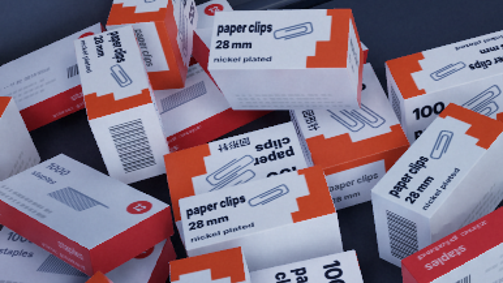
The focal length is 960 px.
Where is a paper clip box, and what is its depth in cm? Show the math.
Pixel: (117, 68)
Endpoints: (100, 32), (140, 179)
Size in the image = √((140 − 100)² + (179 − 32)²) = 152 px
Physical size ≈ 6.2 cm
Depth = focal length × physical size ÷ size in the image = 960 × 6.2 ÷ 152 = 39.2 cm
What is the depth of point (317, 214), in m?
0.324
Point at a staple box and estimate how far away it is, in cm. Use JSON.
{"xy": [68, 192], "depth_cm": 36.2}
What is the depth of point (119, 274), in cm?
34.7
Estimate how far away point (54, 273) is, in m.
0.351
